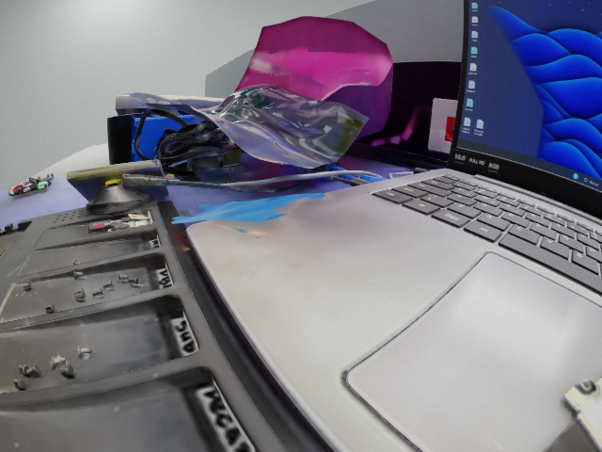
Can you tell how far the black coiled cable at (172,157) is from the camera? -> 23.6 cm.
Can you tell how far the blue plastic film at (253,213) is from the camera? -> 11.9 cm.
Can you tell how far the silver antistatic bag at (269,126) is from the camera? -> 27.1 cm.
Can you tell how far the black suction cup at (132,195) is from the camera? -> 13.9 cm.
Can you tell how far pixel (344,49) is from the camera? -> 27.3 cm.
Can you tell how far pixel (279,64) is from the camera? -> 33.0 cm.
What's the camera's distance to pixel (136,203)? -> 13.8 cm.
